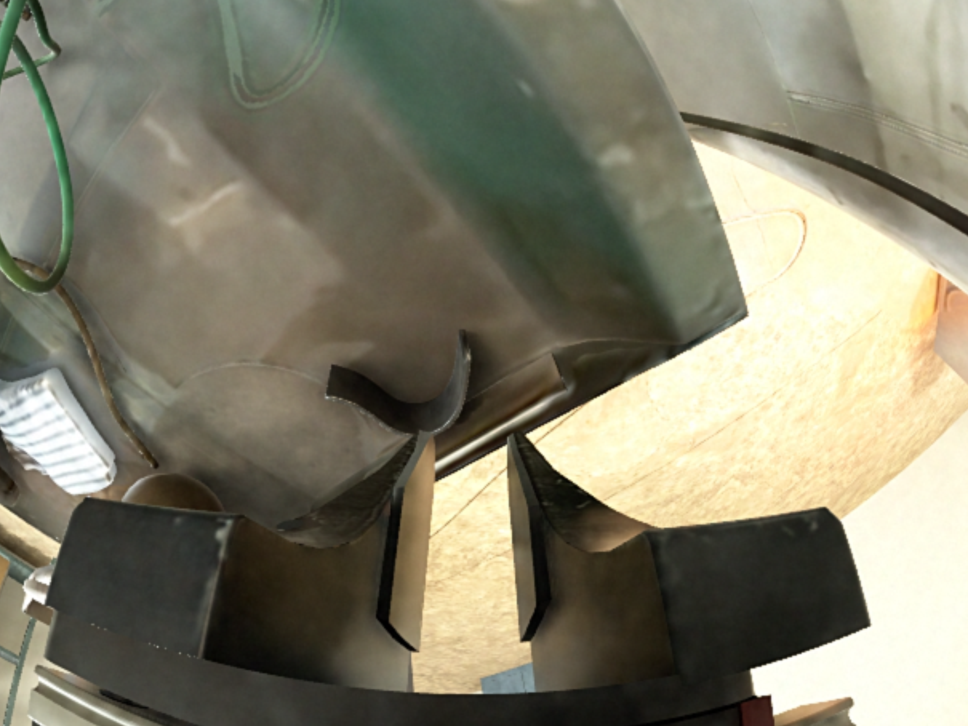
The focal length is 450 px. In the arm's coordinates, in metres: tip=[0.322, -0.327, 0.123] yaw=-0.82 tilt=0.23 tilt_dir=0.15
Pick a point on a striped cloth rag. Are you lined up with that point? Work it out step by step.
Striped cloth rag: pixel (58, 418)
Going straight down, the gripper lands at: (449, 321)
Gap right in the image ≈ -0.202 m
Gap up in the image ≈ -0.013 m
Image right, in the arm's axes = (cos(yaw), sin(yaw)) = (cos(-0.82), sin(-0.82)) = (0.682, -0.731)
Image up, in the arm's axes = (-sin(yaw), cos(yaw)) = (0.731, 0.682)
Move = gap right × image right + gap up × image up = -0.202 × (0.682, -0.731) + (-0.013) × (0.731, 0.682) = (-0.147, 0.139) m
New position = tip + move = (0.322, -0.327) + (-0.147, 0.139) = (0.175, -0.188) m
Distance to move = √((-0.147)² + 0.139²) = 0.202 m
Lined up (within 0.02 m)? 0.202 ≥ 0.02, so no
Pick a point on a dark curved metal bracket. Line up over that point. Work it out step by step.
Dark curved metal bracket: pixel (344, 386)
Going straight down, the gripper lands at: (449, 321)
Gap right in the image ≈ -0.047 m
Gap up in the image ≈ -0.019 m
Image right, in the arm's axes = (cos(yaw), sin(yaw)) = (cos(-0.82), sin(-0.82)) = (0.682, -0.731)
Image up, in the arm's axes = (-sin(yaw), cos(yaw)) = (0.731, 0.682)
Move = gap right × image right + gap up × image up = -0.047 × (0.682, -0.731) + (-0.019) × (0.731, 0.682) = (-0.046, 0.021) m
New position = tip + move = (0.322, -0.327) + (-0.046, 0.021) = (0.276, -0.306) m
Distance to move = √((-0.046)² + 0.021²) = 0.051 m
Lined up before moving (within 0.02 m)? 0.051 ≥ 0.02, so no
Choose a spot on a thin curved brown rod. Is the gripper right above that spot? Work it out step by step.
Thin curved brown rod: pixel (100, 370)
Going straight down, the gripper lands at: (449, 321)
Gap right in the image ≈ -0.167 m
Gap up in the image ≈ 0.004 m
Image right, in the arm's axes = (cos(yaw), sin(yaw)) = (cos(-0.82), sin(-0.82)) = (0.682, -0.731)
Image up, in the arm's axes = (-sin(yaw), cos(yaw)) = (0.731, 0.682)
Move = gap right × image right + gap up × image up = -0.167 × (0.682, -0.731) + 0.004 × (0.731, 0.682) = (-0.111, 0.125) m
New position = tip + move = (0.322, -0.327) + (-0.111, 0.125) = (0.211, -0.202) m
Distance to move = √((-0.111)² + 0.125²) = 0.167 m
Lined up (within 0.02 m)? 0.167 ≥ 0.02, so no
